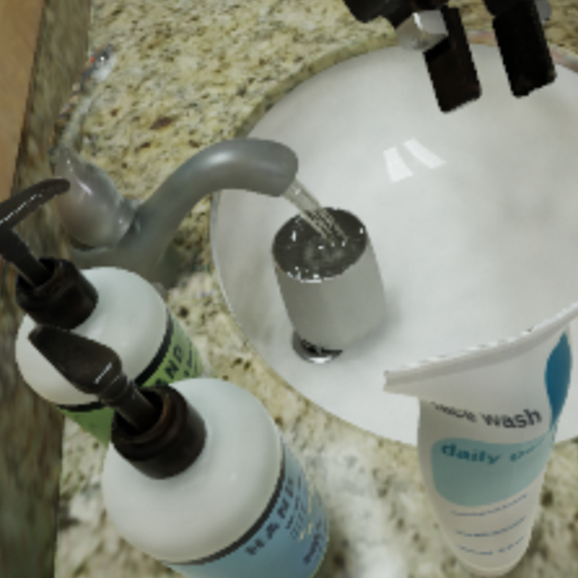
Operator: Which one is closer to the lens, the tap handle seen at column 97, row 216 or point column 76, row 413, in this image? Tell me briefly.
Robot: Point column 76, row 413, I think.
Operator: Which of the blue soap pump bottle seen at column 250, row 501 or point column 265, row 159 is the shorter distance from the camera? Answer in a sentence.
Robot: The blue soap pump bottle seen at column 250, row 501 is closer.
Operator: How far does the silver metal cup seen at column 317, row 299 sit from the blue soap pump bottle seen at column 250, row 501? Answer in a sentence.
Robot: They're about 10.6 inches apart.
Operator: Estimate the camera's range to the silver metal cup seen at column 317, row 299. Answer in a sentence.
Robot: The depth is 18.5 inches.
